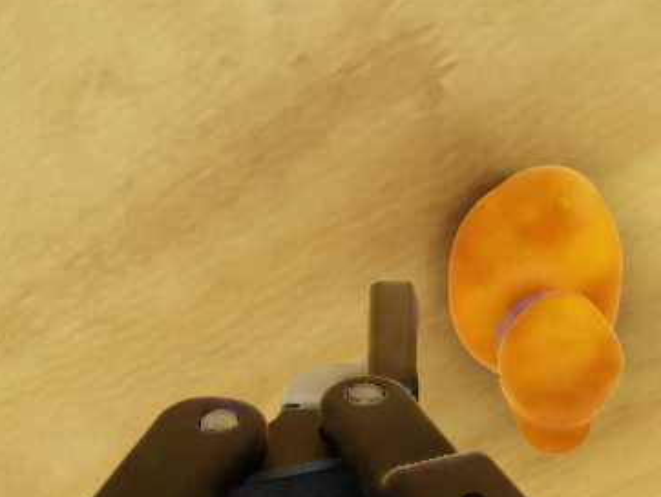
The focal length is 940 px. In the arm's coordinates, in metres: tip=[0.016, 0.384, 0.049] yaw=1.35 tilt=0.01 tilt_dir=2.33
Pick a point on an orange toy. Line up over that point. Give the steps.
Orange toy: at (510, 251)
Spot straight below the gripper: (528, 267)
Gap right in the image ≈ -0.004 m
Gap up in the image ≈ 0.003 m
Image right, in the arm's axes = (cos(yaw), sin(yaw)) = (cos(1.35), sin(1.35)) = (0.219, 0.976)
Image up, in the arm's axes = (-sin(yaw), cos(yaw)) = (-0.976, 0.219)
Move = gap right * image right + gap up * image up = -0.004 * (0.219, 0.976) + 0.003 * (-0.976, 0.219) = (-0.004, -0.003) m
Goal = tip + move = (0.016, 0.384) + (-0.004, -0.003) = (0.012, 0.381) m
Length of the move = sqrt((-0.004)^2 + (-0.003)^2) = 0.005 m
Lined up before moving (within 0.02 m)? 0.005 < 0.02, so yes
